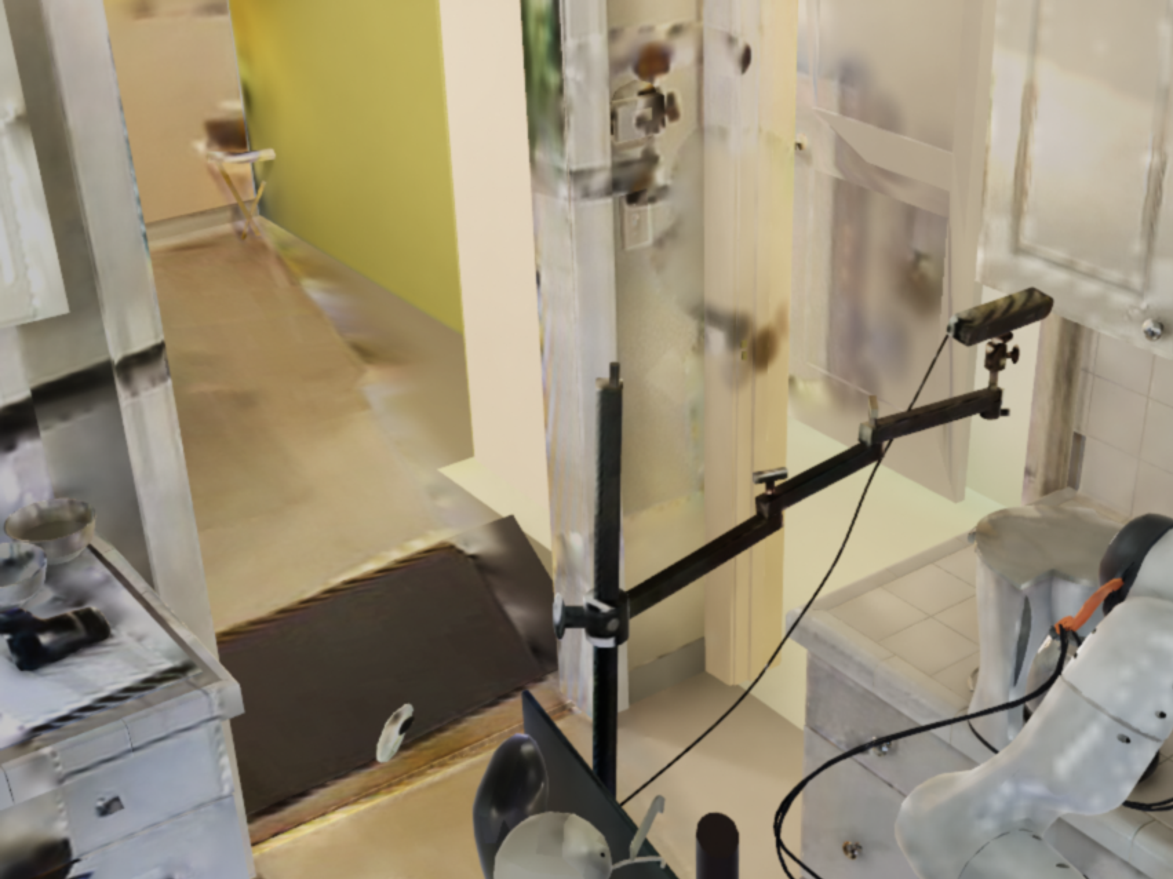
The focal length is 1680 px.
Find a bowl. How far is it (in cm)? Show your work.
Pixel: (43, 520)
Opposite edges: (5, 531), (93, 531)
Size in the image = 93 − 5 = 88 px
Actual size ≈ 13.4 cm
Distance = focal length × actual size / size in the image = 1680 × 13.4 / 88 = 255.8 cm
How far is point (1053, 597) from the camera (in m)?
2.08
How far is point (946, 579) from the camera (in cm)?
262.6
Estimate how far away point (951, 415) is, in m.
2.01
